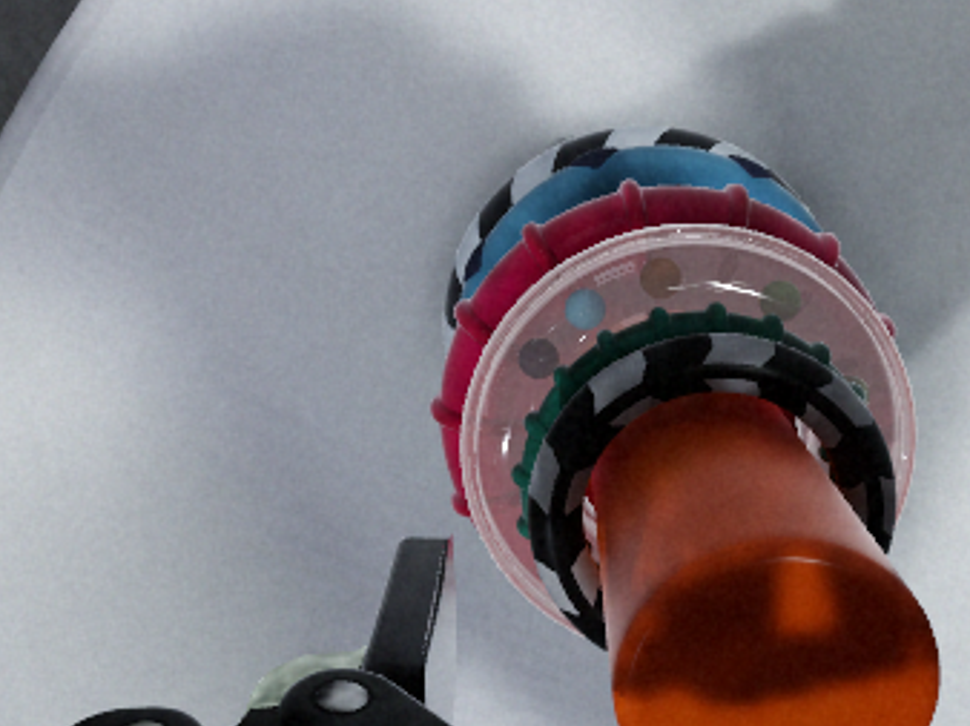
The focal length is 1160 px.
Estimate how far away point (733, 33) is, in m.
0.30
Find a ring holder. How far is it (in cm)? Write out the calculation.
Position in the image: (721, 649)
Edge pixels: (614, 707), (863, 528)
Span in the image = sqrt((863 - 614)^2 + (707 - 528)^2) = 307 px
Real span ≈ 3.9 cm
Depth = focal length * real span / span in the image = 1160 * 3.9 / 307 = 14.7 cm
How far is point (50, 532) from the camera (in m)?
0.34
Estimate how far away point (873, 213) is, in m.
0.32
